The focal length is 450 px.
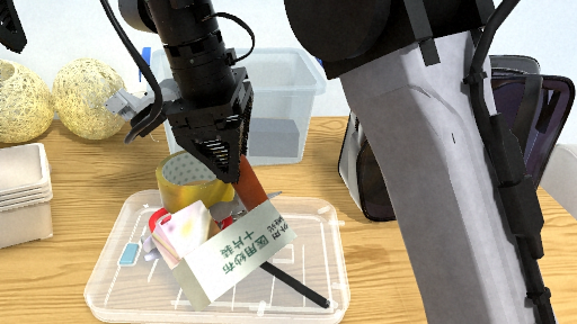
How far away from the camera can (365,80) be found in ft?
0.716

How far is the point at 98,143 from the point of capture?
74.1 centimetres

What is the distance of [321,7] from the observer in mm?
209

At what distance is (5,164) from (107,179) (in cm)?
13.5

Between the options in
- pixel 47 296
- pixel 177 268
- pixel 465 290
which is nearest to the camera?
pixel 465 290

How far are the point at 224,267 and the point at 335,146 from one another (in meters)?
0.399

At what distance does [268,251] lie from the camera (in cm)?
44.6

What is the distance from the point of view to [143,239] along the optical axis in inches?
19.55

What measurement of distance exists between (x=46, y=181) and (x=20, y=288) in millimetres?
116

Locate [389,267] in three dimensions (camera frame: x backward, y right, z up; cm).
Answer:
(-53.4, 12.0, -12.6)

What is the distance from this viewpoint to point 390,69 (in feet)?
0.672

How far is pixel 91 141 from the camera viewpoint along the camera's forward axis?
746 mm

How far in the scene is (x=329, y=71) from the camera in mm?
238

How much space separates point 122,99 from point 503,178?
1.189 feet

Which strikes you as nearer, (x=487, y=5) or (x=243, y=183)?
(x=487, y=5)

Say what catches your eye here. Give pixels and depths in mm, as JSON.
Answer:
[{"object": "pen", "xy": [280, 275], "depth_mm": 492}, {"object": "cream woven sphere", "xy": [28, 134], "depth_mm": 699}, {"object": "red scissors", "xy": [156, 216], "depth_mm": 523}]

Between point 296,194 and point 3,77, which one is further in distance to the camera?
point 3,77

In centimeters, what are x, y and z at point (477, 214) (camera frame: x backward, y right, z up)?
(-20.7, 8.7, -2.4)
